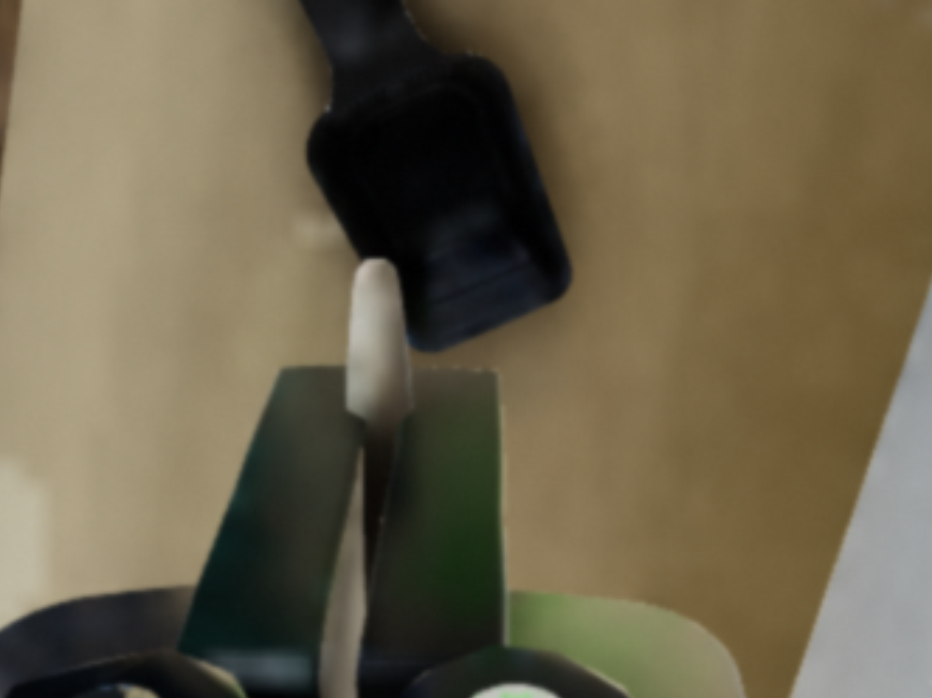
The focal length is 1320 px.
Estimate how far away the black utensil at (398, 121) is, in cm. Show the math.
True size ≈ 4.5 cm
Edges: (307, 153), (509, 83)
Size in pixels = √((509 − 307)² + (153 − 83)²) = 214 px
Distance from the camera = focal length × true size / size in pixels = 1320 × 4.5 / 214 = 27.8 cm
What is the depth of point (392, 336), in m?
0.09
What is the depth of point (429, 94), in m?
0.29
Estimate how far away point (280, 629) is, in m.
0.07
